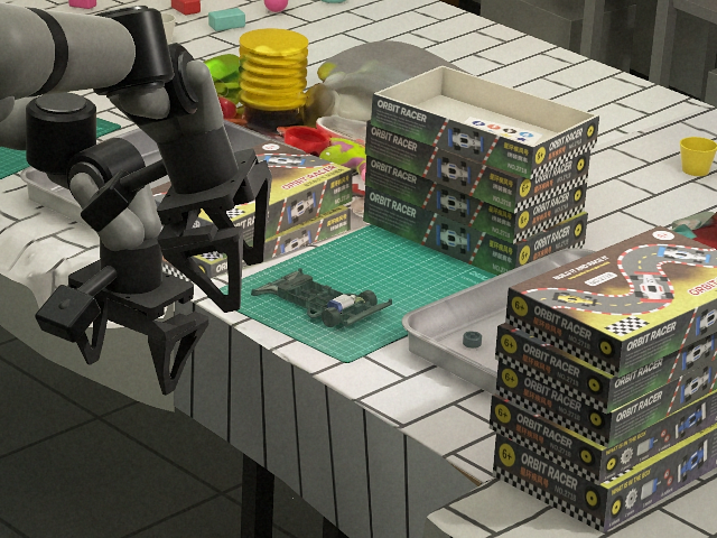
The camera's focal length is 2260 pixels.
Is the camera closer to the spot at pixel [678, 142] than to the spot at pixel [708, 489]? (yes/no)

No

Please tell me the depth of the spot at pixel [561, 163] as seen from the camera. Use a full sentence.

The estimated depth of the spot at pixel [561, 163] from the camera is 2.63 m.

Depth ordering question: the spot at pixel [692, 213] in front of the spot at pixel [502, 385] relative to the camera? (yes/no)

No

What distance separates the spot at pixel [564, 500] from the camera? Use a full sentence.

Along the camera's viewing axis, the spot at pixel [564, 500] is 2.20 m out.

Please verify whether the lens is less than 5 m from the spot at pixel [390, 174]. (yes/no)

Yes

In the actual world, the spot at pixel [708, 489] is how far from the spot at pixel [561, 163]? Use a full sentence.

The spot at pixel [561, 163] lies at a distance from the spot at pixel [708, 489] of about 0.52 m.

